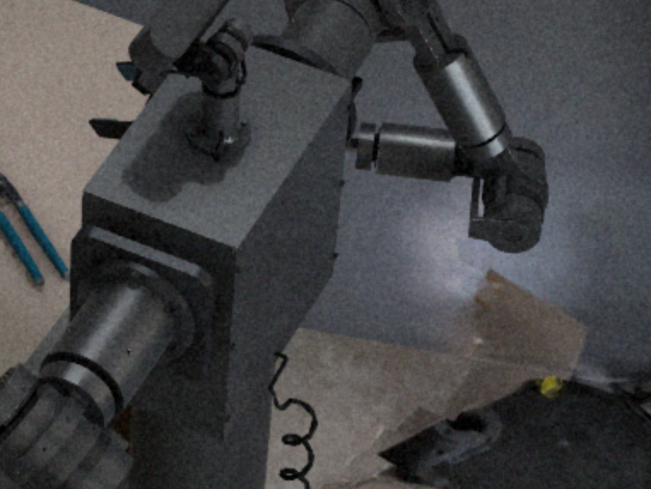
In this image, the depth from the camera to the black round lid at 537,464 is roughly 4.93 m.
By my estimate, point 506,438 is 4.96 m from the camera.
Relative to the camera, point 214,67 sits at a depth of 3.36 m.
